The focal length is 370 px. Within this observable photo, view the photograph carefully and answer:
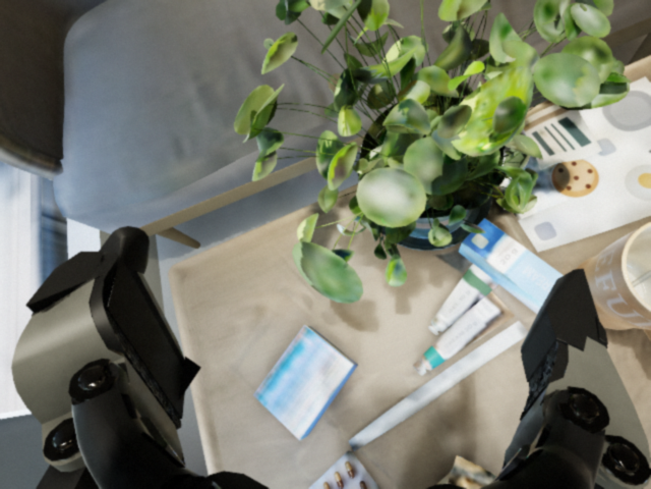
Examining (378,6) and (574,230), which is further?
(574,230)

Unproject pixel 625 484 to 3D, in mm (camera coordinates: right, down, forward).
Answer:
(56, 45, 69)

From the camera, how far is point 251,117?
262 millimetres

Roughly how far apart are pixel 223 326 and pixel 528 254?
38.7 centimetres

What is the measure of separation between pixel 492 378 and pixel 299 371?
219mm

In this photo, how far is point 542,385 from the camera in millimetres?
89

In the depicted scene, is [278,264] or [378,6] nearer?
[378,6]

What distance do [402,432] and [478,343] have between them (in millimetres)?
133

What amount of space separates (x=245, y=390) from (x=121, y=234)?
0.428 metres

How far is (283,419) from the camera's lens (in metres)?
0.427

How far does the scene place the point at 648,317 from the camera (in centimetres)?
29.6

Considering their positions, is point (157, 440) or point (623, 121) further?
point (623, 121)

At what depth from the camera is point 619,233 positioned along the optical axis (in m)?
0.419

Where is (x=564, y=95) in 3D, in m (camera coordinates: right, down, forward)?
(0.165, -0.103, 0.254)

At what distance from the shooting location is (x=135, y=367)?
8.8 cm

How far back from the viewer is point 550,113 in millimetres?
470

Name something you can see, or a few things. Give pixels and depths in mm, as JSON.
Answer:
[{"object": "green potted plant", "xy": [404, 193], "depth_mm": 242}, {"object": "long white wrapped straw", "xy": [490, 346], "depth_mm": 416}, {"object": "white tube", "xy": [476, 291], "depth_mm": 435}]

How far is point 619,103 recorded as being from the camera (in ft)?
1.495
